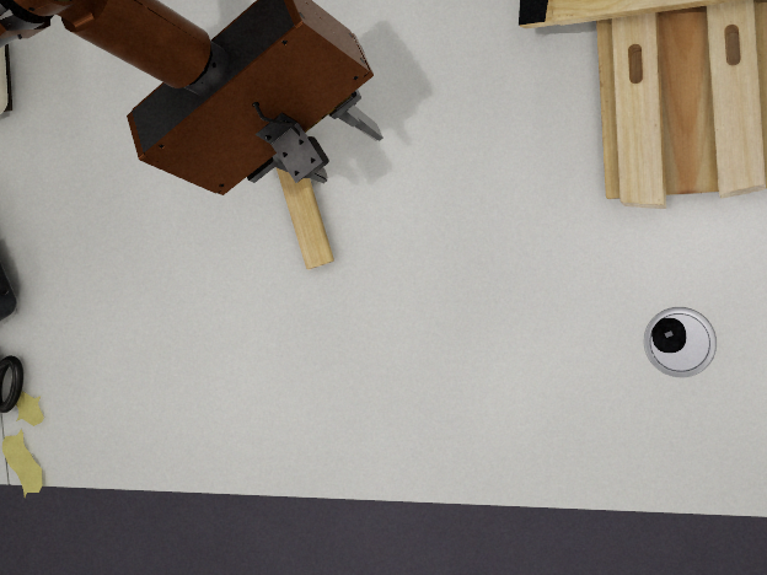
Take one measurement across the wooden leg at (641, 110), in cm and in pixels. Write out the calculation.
Actual size ≈ 3.5 cm
Edge pixels: (616, 112), (662, 110)
Size in the image = √((662 - 616)² + (112 - 110)²) = 46 px
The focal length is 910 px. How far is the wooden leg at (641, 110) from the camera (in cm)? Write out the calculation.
Distance from the camera = focal length · actual size / size in the image = 910 · 3.5 / 46 = 69.2 cm
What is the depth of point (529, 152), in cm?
78.2
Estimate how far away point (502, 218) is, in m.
0.794
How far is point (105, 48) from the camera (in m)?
0.547
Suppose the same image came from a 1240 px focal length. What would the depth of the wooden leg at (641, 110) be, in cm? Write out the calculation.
Distance from the camera = focal length · actual size / size in the image = 1240 · 3.5 / 46 = 94.3 cm
